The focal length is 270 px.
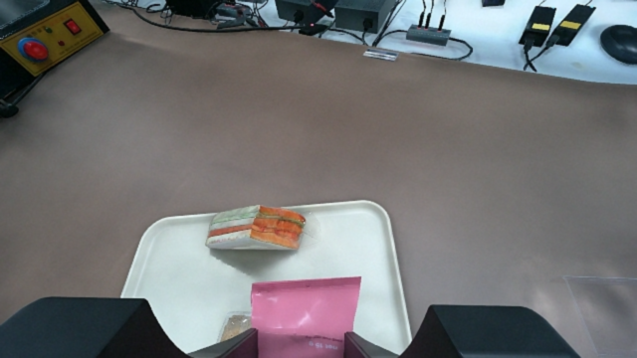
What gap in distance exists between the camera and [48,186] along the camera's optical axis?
516 millimetres

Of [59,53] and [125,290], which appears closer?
[125,290]

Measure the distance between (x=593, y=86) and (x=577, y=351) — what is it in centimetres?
46.3

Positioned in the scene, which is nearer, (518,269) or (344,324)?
(344,324)

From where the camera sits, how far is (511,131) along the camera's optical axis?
1.483 feet

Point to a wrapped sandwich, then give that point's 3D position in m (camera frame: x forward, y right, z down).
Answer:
[242, 222], at (0.316, -0.090, 0.051)

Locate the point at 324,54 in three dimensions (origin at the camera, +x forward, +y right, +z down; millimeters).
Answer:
(642, 16, -301)

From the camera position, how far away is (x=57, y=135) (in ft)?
1.964

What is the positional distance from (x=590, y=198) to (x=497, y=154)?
0.419 ft

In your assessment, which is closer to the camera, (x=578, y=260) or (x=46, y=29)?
(x=578, y=260)

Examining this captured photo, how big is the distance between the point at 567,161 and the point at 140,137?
773 mm

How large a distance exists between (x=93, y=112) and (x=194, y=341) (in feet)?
1.963

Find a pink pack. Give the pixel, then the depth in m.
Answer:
(325, 312), 0.132 m

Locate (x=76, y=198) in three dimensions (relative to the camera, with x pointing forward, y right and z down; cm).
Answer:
(49.1, -44.7, 3.6)

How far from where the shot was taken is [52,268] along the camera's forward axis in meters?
0.419

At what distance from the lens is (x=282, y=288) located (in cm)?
14.1

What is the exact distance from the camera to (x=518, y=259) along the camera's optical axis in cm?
34.3

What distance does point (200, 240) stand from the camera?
0.410 m

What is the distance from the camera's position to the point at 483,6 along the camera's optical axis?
2.244 feet
